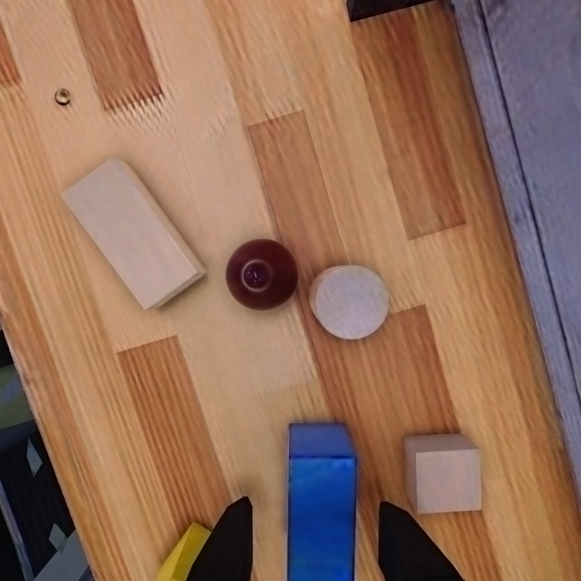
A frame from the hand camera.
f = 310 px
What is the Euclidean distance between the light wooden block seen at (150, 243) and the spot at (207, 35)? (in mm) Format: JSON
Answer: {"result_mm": 100}
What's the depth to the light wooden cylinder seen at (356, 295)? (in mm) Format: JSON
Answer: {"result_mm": 119}
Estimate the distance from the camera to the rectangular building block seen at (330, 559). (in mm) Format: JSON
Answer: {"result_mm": 127}
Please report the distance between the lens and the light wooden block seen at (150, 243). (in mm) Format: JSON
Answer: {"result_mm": 131}
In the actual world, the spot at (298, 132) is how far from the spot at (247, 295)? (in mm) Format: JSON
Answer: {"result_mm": 83}
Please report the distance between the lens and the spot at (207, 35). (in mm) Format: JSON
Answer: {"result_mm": 141}
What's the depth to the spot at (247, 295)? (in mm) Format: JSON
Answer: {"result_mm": 120}
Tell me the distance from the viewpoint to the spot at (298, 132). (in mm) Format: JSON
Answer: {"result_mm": 144}
